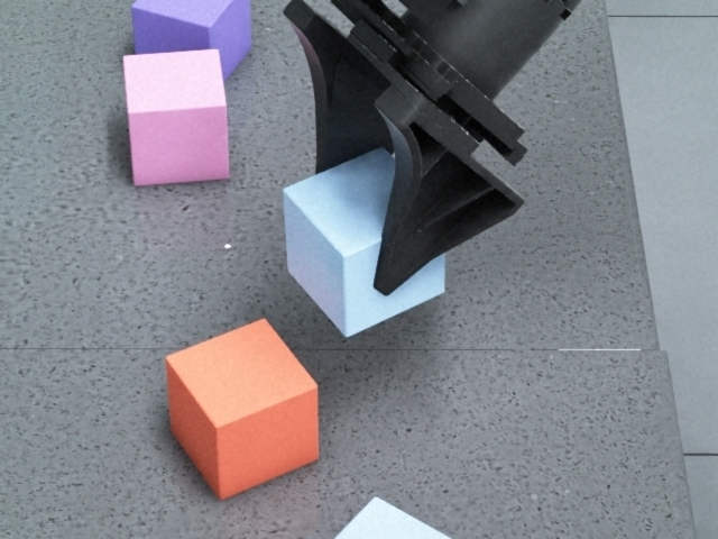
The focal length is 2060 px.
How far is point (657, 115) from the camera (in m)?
2.63
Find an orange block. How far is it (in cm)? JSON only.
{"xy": [213, 385], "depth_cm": 98.8}
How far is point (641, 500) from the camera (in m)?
1.01
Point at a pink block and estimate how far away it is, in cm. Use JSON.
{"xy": [184, 149], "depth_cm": 116.5}
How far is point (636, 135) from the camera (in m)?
2.60
